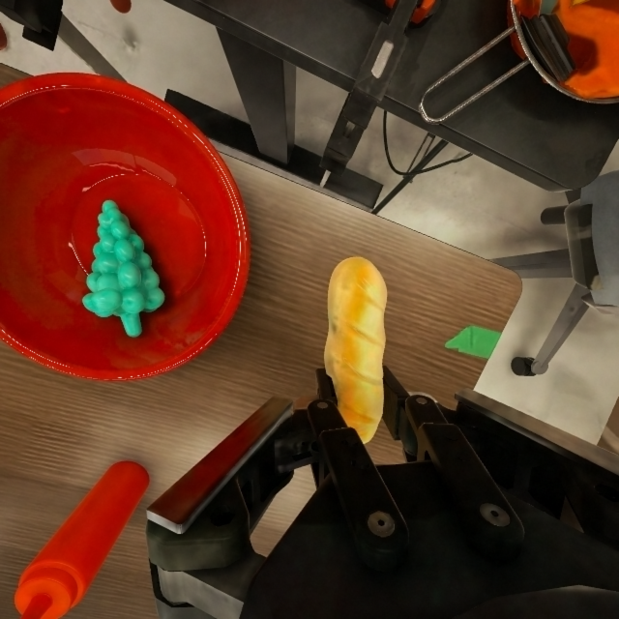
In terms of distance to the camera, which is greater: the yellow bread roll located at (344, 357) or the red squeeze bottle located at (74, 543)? red squeeze bottle
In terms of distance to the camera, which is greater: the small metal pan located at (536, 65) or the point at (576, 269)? point at (576, 269)
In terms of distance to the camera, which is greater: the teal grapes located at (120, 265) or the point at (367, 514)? teal grapes located at (120, 265)
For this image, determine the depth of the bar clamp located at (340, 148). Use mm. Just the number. 236
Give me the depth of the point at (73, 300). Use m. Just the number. 0.20
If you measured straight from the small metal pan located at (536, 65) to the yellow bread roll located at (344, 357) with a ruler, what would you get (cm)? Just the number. 21
